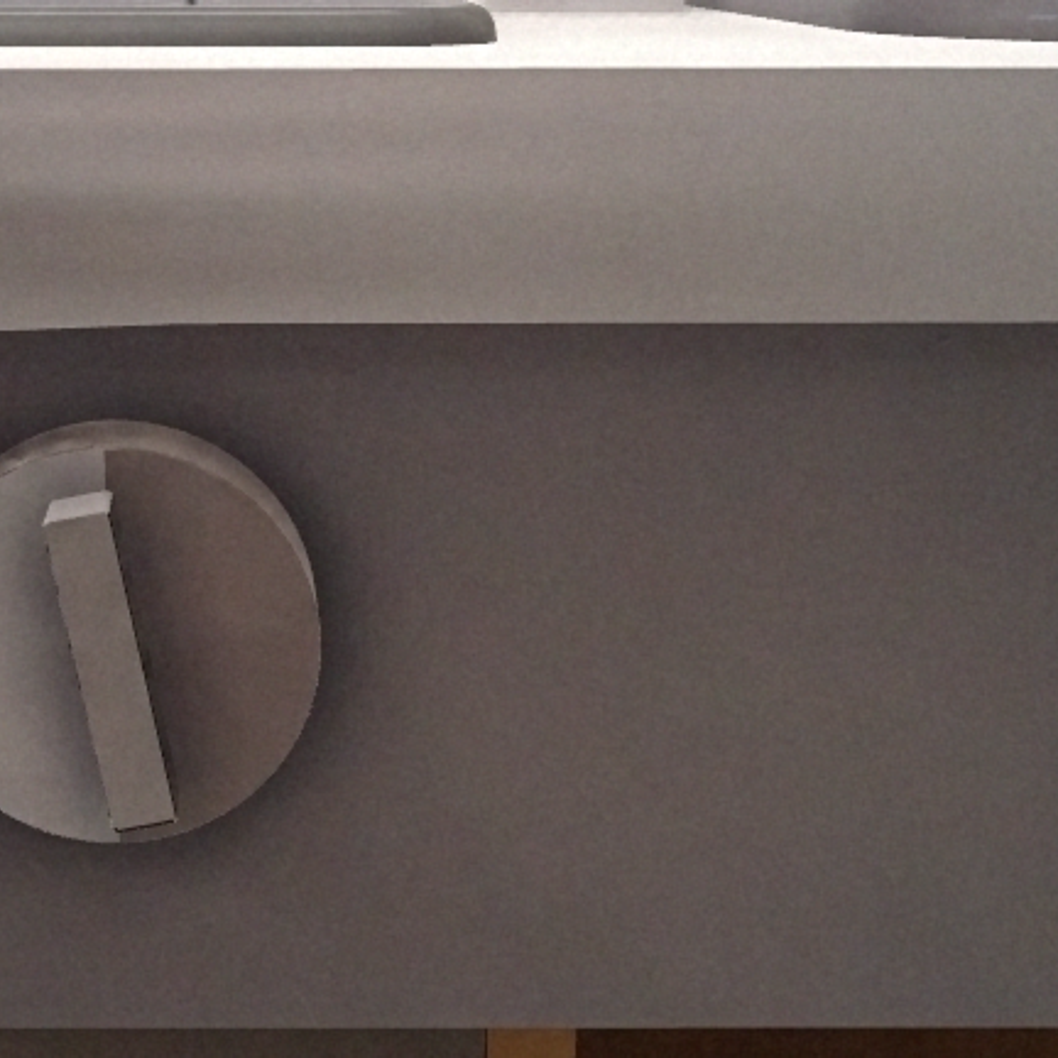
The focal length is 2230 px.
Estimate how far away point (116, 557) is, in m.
0.209
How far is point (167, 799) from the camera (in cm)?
21.6
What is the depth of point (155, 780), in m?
0.215
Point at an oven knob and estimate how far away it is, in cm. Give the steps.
Location: (184, 608)
Edge pixels: (112, 419), (112, 841)
Span in pixels = 841 - 419 = 422 px
Actual span ≈ 4.1 cm
Distance = focal length * actual span / span in pixels = 2230 * 4.1 / 422 = 21.7 cm
